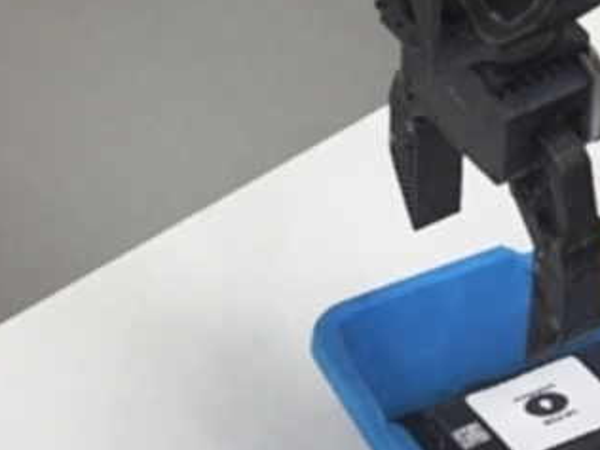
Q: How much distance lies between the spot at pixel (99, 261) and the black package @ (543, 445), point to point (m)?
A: 1.46 m
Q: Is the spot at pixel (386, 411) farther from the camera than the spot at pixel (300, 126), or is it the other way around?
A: The spot at pixel (300, 126)
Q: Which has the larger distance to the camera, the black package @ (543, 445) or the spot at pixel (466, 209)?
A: The spot at pixel (466, 209)
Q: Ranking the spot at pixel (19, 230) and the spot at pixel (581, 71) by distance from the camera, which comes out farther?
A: The spot at pixel (19, 230)
